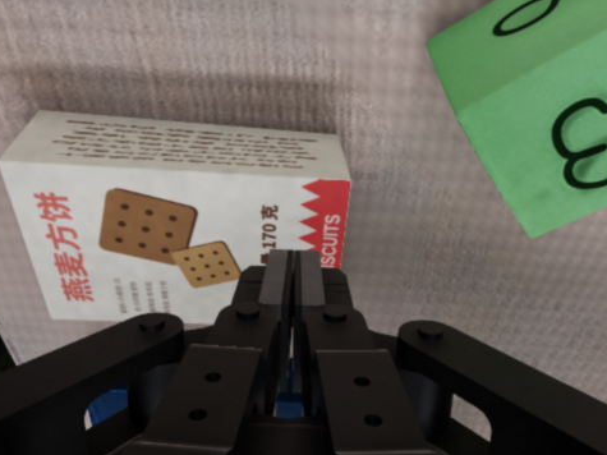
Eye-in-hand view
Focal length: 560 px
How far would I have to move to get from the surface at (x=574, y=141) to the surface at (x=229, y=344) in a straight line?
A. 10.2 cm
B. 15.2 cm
B

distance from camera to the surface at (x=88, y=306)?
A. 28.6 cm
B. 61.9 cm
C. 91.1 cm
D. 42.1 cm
A

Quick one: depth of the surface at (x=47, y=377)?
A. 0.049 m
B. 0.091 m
B

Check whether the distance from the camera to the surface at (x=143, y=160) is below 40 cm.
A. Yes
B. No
A

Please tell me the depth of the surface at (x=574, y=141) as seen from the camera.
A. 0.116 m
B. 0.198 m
B

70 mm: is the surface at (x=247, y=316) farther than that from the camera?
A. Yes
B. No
A

